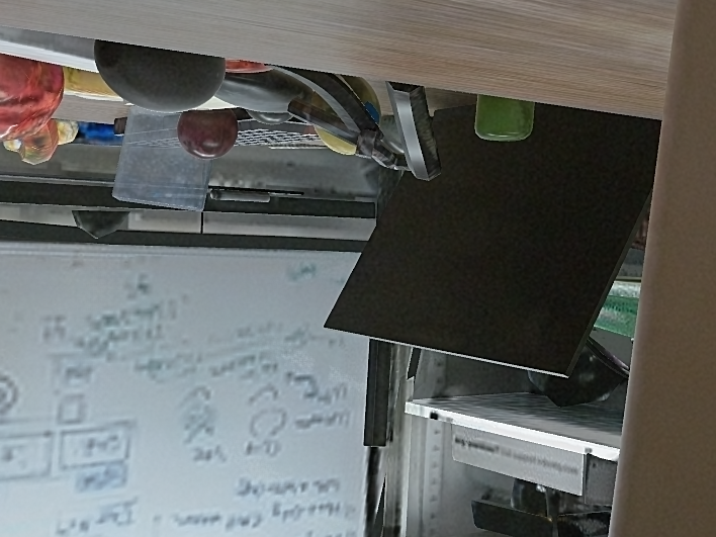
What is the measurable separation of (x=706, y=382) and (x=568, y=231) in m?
0.73

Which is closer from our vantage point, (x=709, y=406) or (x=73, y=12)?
(x=709, y=406)

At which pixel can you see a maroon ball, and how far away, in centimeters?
[219,139], 100.0 centimeters

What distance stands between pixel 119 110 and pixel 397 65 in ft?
2.30

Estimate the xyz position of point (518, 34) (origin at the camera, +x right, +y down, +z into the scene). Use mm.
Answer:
(58, -84, 421)

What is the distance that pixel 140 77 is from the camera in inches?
23.11

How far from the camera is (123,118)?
1222 millimetres

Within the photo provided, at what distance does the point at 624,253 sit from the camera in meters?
0.72

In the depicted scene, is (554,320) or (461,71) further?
(554,320)

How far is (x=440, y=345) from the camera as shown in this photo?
2.699 feet

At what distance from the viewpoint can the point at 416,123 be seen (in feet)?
2.28

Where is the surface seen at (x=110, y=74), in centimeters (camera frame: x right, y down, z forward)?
(-12.2, -9.6, 58.7)

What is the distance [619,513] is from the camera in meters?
0.06

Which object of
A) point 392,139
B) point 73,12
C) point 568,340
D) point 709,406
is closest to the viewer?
point 709,406

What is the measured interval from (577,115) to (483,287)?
0.14 metres

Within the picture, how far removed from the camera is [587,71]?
19.59 inches

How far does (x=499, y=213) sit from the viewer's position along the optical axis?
0.85m

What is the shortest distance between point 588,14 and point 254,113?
0.50 metres
